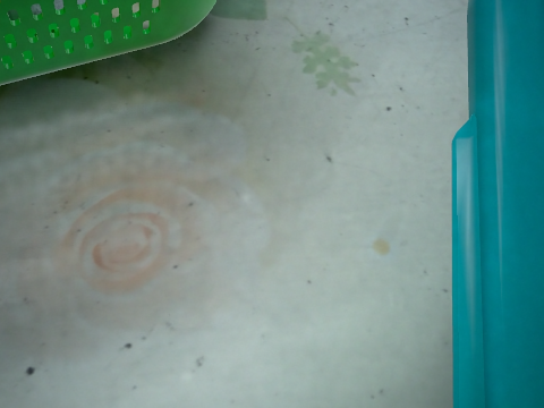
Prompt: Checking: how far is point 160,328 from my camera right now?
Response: 19.1 centimetres.

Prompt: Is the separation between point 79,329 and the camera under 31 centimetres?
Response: Yes.

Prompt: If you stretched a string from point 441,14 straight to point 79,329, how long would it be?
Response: 20.1 centimetres.

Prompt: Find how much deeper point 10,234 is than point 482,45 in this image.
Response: 8.3 centimetres.

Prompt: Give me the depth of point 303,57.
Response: 25.3 centimetres.

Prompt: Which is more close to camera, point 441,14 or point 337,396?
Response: Point 337,396.

